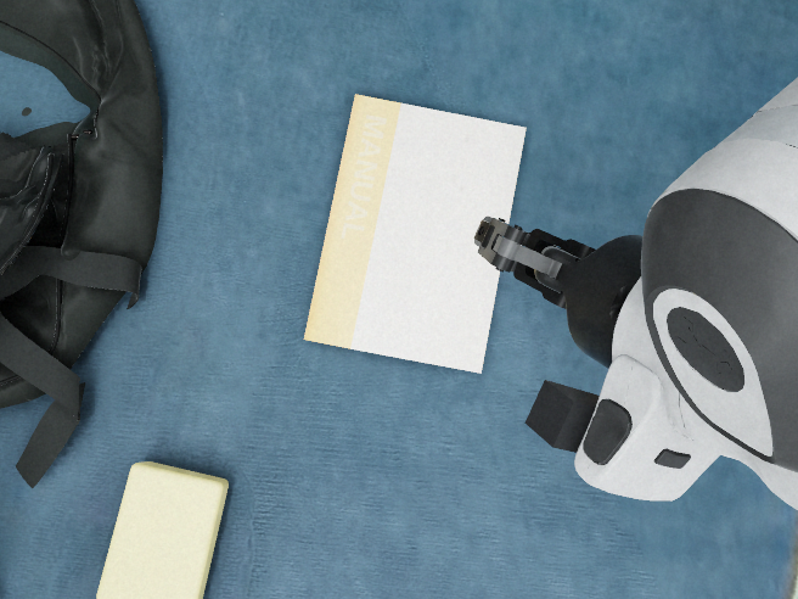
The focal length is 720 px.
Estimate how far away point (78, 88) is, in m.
0.59
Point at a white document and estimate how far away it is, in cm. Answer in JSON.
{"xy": [389, 183], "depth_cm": 59.5}
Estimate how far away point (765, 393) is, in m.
0.21
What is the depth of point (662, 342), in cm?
25.2
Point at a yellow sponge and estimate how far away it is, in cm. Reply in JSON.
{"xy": [175, 516], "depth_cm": 54.3}
